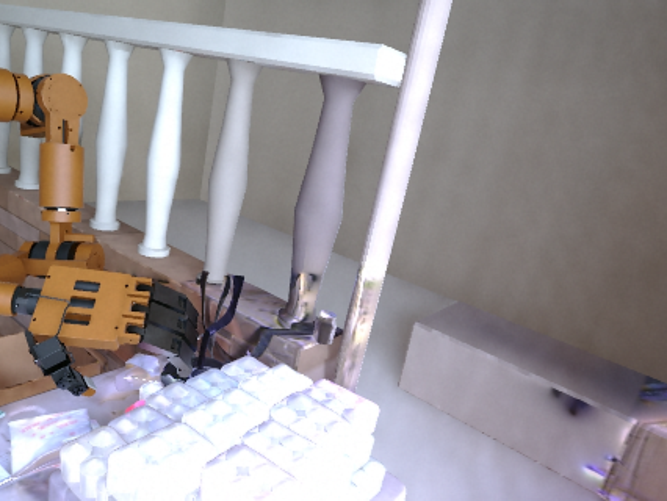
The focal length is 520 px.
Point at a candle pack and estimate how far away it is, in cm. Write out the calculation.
Position in the image: (274, 445)
Edges: (258, 424), (325, 483)
Size in pixels = √((325 - 258)² + (483 - 424)²) = 89 px
Physical size ≈ 11.6 cm
Depth = focal length · physical size / size in pixels = 520 · 11.6 / 89 = 67.8 cm
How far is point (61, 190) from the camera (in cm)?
102.1
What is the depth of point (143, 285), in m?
0.831
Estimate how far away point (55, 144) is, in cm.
101.3
